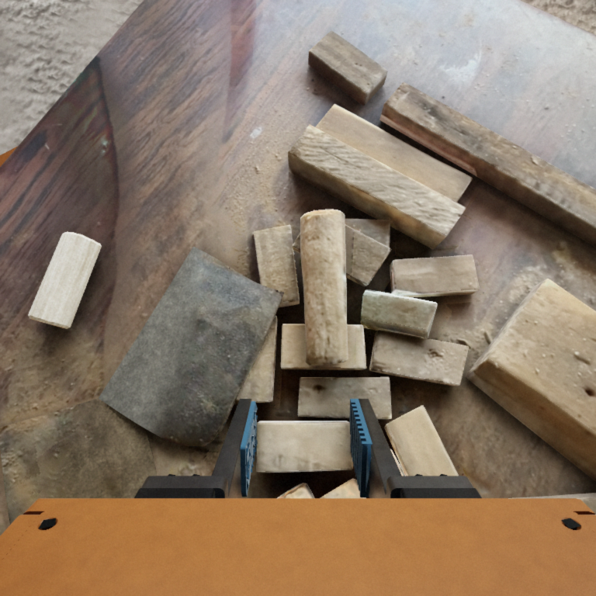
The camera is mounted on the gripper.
Am I to the right of the long wooden bar seen at (560, 189), meaning I should slide left?
A) No
B) Yes
A) No
I want to know the distance between the gripper fingertips and the long wooden cylinder seen at (318, 225).
A) 4.4 cm
B) 9.6 cm
B) 9.6 cm
How far in the gripper's pointing direction does the long wooden bar seen at (560, 189) lie beyond the fingertips?
A) 11.7 cm
B) 25.1 cm
C) 2.5 cm
D) 5.5 cm
D) 5.5 cm
What's the remaining forward stroke to the sawn block seen at (372, 181)?
A) 2.6 cm
B) 4.9 cm
B) 4.9 cm
How should I move — left/right, up/down — so the gripper aims at the sawn block seen at (372, 181)?
A) 3.8 cm to the right / 11.6 cm up
B) 3.8 cm to the left / 11.6 cm up
C) 3.8 cm to the right / 11.6 cm down
D) 3.8 cm to the left / 11.6 cm down
A) 3.8 cm to the right / 11.6 cm up
Vertically, in the gripper's view, how far is the long wooden bar seen at (560, 189) from the jaws' center line?
A) 11.2 cm up
B) 11.2 cm down
A) 11.2 cm up
